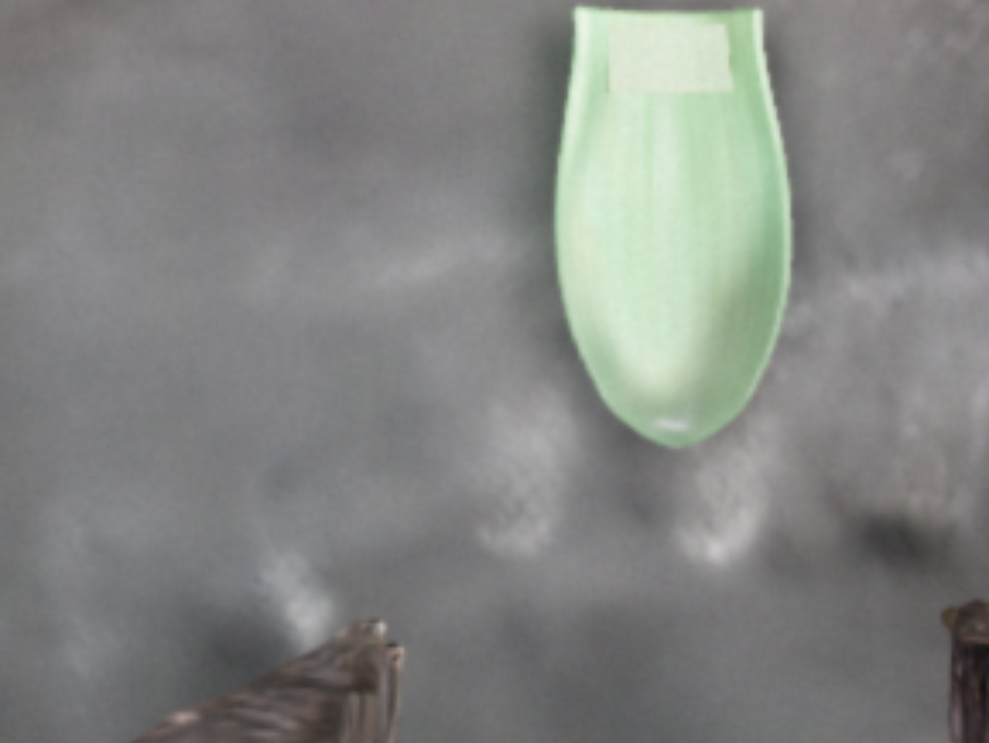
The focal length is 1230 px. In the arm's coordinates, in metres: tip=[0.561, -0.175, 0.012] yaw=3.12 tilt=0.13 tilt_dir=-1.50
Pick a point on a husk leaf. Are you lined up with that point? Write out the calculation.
Husk leaf: pixel (675, 330)
Spot straight below the gripper: (663, 363)
Error right in the picture ≈ 0.002 m
Error up in the picture ≈ 0.005 m
Picture right, in the arm's axes = (cos(yaw), sin(yaw)) = (cos(3.12), sin(3.12)) = (-1.000, 0.022)
Picture up, in the arm's axes = (-sin(yaw), cos(yaw)) = (-0.022, -1.000)
Move = error right × picture right + error up × picture up = 0.002 × (-1.000, 0.022) + 0.005 × (-0.022, -1.000) = (-0.002, -0.005) m
Target = tip + move = (0.561, -0.175) + (-0.002, -0.005) = (0.559, -0.180) m
Length of the move = √((-0.002)² + (-0.005)²) = 0.005 m
Lined up (within 0.02 m)? 0.005 < 0.02, so yes
